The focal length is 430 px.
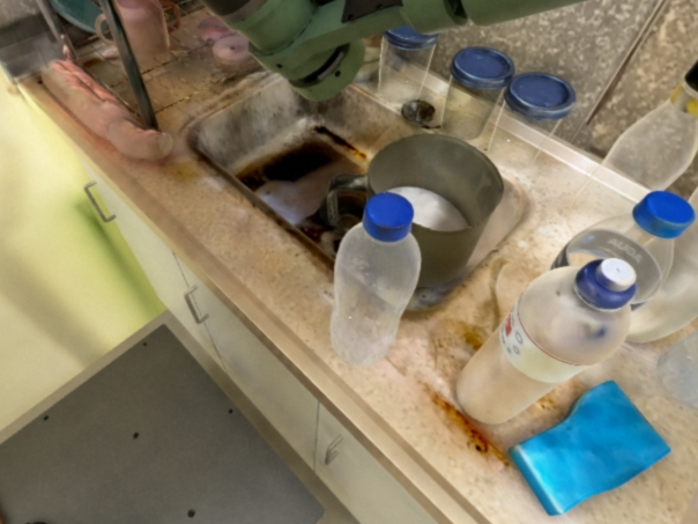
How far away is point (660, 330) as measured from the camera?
45.9 centimetres

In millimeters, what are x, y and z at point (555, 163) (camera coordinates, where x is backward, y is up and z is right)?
(-657, 145, 301)

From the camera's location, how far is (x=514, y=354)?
0.325 meters

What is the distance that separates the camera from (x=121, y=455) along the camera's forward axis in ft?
2.694

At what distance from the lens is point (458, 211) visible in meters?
0.690

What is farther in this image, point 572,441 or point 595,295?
point 572,441

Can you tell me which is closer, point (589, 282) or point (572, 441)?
point (589, 282)

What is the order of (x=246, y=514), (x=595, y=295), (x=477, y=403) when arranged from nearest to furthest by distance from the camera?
(x=595, y=295) → (x=477, y=403) → (x=246, y=514)

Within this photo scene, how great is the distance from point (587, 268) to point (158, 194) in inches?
19.97

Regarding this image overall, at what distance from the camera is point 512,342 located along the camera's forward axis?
32.3 centimetres

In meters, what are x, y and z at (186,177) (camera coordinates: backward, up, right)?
(-0.590, 0.118, -0.226)

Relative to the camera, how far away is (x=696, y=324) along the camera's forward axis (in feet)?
1.709

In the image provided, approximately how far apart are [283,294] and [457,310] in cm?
19.9

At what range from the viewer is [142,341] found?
95.1cm

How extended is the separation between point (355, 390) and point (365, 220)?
214 millimetres

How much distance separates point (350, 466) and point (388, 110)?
22.96 inches

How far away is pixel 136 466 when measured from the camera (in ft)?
2.667
